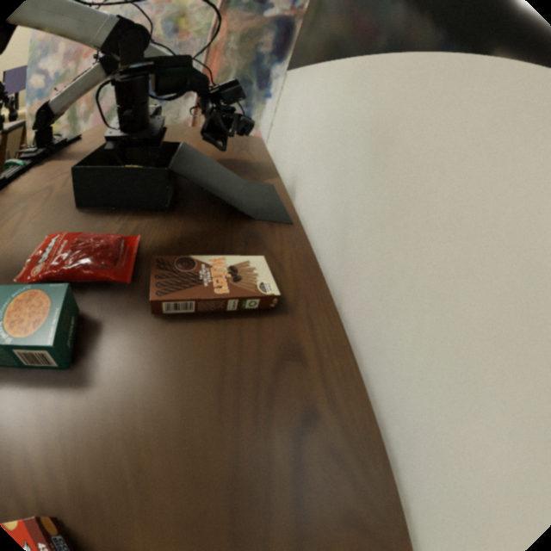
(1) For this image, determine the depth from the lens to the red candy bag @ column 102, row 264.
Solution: 252 millimetres
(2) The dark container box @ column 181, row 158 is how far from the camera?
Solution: 421 millimetres
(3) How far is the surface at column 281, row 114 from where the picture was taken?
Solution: 1082 millimetres
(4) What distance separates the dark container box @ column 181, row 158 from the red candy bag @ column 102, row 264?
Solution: 267 millimetres
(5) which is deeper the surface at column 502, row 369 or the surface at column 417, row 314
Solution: the surface at column 417, row 314
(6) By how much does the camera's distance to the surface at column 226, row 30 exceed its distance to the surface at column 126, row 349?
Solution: 652 millimetres
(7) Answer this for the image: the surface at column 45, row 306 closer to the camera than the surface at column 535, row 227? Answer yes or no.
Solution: no
